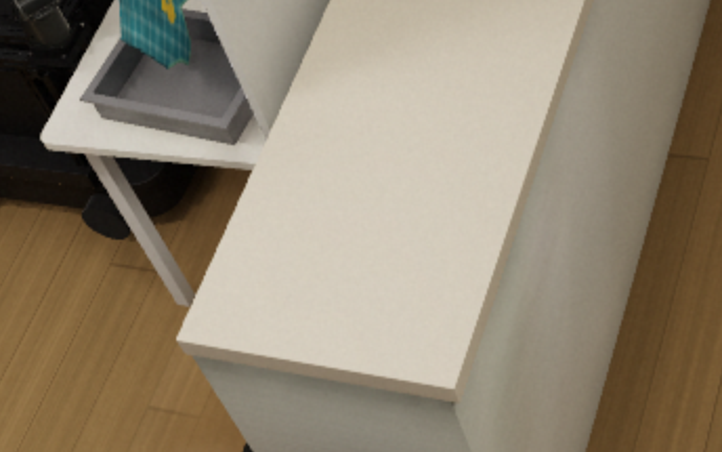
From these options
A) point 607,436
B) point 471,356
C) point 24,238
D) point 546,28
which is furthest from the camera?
point 24,238

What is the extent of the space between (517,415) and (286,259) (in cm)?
54.8

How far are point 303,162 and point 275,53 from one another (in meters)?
0.283

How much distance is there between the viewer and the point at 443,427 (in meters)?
2.528

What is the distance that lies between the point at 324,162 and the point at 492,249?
39.1 centimetres

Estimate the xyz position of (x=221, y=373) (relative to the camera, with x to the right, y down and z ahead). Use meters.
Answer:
(-0.249, 0.262, 2.647)

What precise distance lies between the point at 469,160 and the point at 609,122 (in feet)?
2.110

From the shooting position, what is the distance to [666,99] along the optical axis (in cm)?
369.0

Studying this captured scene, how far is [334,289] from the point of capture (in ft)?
8.396

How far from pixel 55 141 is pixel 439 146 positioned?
3.314 feet

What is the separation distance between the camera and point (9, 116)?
13.086 ft

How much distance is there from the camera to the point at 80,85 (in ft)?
11.059

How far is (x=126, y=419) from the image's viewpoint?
146.16 inches

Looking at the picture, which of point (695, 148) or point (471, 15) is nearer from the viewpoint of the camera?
point (471, 15)

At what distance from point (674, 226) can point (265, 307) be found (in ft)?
4.691

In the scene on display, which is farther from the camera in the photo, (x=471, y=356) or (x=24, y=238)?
(x=24, y=238)

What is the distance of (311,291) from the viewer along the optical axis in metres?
2.569

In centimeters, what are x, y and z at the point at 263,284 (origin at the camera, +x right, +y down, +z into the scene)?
(-17.1, 10.3, 260.3)

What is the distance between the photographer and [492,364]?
103.20 inches

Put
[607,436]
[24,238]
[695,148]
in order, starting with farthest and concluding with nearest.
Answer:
1. [24,238]
2. [695,148]
3. [607,436]

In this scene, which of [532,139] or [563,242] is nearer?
[532,139]

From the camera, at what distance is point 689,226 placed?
3639 millimetres

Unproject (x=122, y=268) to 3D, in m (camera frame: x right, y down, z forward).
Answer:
(-0.646, 0.114, 4.015)
